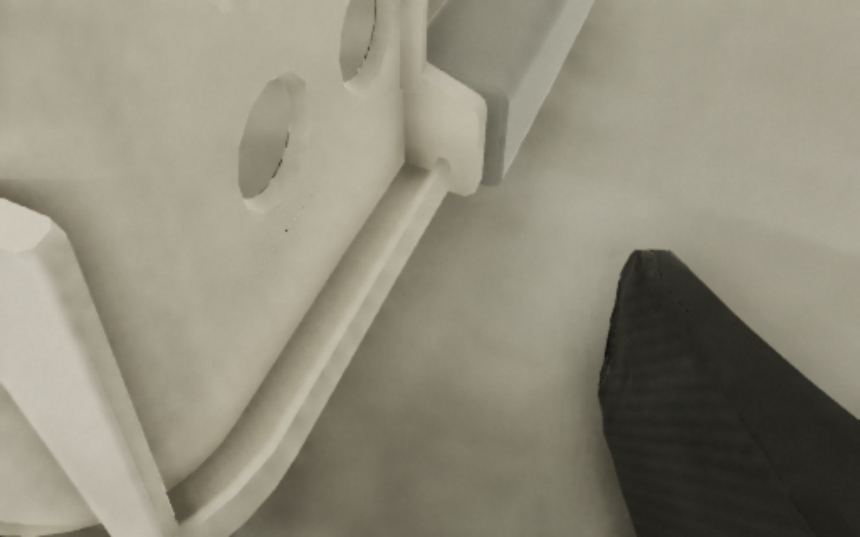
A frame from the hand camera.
### Within 48 mm, is the end effector aimed at pixel <540, 271>? Answer yes or no.
Yes.

### Please report the left/right offset of pixel <857, 213> from the gripper.
69 mm to the right.

### Is pixel <613, 220> positioned less than 30 mm from the arm's fingertips? Answer yes or no.
No.

### What's the approach-axis offset to pixel <540, 271> from the fingertips?
21 mm.

### If the end effector travels 10 mm straight along where it's pointed, does it stop short of pixel <857, 213>? Answer yes or no.
Yes.

